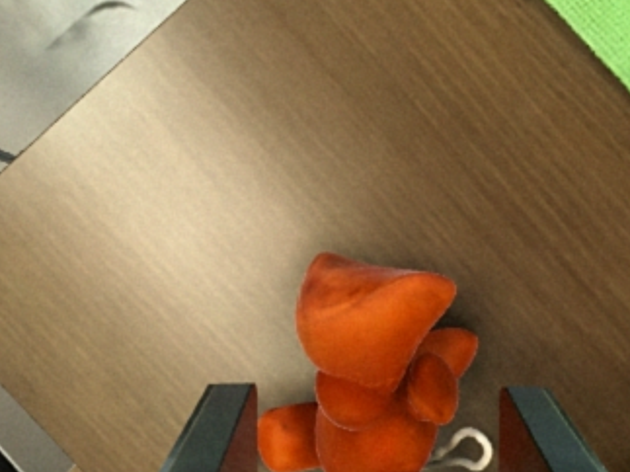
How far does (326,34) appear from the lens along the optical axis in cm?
21.1

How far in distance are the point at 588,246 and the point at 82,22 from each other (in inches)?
33.44

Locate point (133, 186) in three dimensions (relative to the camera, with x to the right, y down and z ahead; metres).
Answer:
(-0.055, -0.016, 0.222)

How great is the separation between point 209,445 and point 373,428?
10.9cm

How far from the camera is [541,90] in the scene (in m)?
0.21

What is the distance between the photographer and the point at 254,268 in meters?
0.22

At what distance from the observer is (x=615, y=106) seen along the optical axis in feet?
0.69

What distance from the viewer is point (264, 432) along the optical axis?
21.7 cm

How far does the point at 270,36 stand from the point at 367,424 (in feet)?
0.37

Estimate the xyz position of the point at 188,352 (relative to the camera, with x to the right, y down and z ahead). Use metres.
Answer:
(-0.038, 0.034, 0.230)

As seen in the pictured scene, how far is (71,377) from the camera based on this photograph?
0.23m

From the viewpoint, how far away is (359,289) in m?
0.18

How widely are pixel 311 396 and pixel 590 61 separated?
0.437 ft

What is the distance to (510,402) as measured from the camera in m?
0.11

